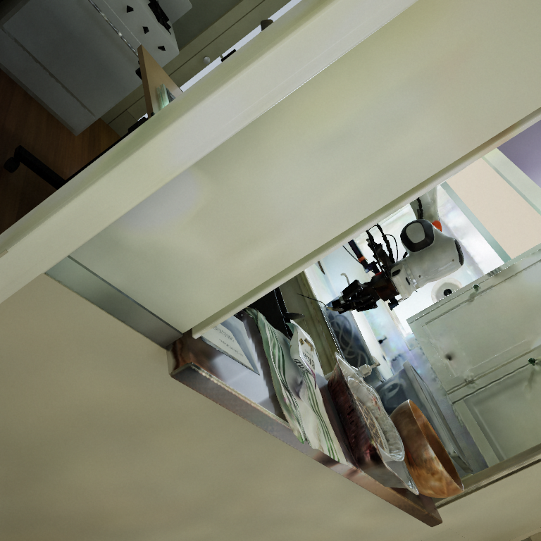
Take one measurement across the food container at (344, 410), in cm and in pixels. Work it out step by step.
True size ≈ 33.9 cm
Edge pixels: (335, 352), (391, 487)
Size in the image = sqrt((391 - 335)^2 + (487 - 352)^2) = 146 px
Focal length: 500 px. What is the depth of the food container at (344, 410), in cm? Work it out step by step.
Depth = focal length * true size / size in the image = 500 * 33.9 / 146 = 116.1 cm
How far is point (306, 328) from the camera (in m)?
2.57
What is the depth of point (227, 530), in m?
1.32
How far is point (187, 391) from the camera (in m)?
0.86
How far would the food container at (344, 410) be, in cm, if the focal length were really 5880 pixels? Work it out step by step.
Depth = focal length * true size / size in the image = 5880 * 33.9 / 146 = 1365.3 cm
